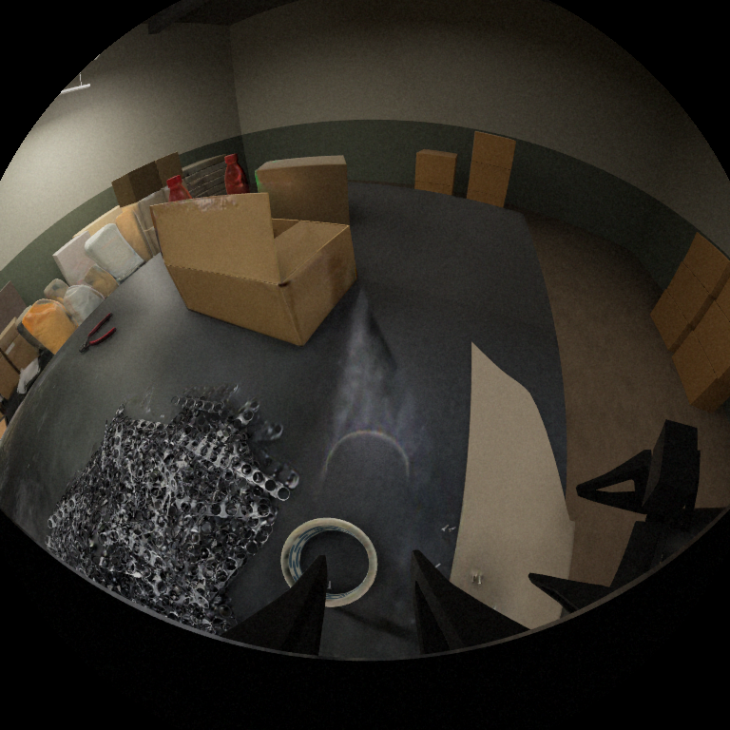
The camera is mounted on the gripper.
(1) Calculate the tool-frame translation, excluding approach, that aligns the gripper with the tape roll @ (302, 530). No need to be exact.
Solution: 2 inches to the left / 4 inches down
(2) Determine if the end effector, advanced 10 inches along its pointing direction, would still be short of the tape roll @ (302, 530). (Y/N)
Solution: N
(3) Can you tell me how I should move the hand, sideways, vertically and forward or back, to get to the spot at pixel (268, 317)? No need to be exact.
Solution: 6 inches to the left / 5 inches up / 14 inches forward
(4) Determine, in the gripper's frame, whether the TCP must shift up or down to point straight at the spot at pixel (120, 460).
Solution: down
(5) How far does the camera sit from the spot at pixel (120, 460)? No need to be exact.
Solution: 11 inches
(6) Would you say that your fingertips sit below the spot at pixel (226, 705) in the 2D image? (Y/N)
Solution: N
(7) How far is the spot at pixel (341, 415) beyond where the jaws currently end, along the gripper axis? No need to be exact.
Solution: 11 inches
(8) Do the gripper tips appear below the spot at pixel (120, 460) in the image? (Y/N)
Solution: Y
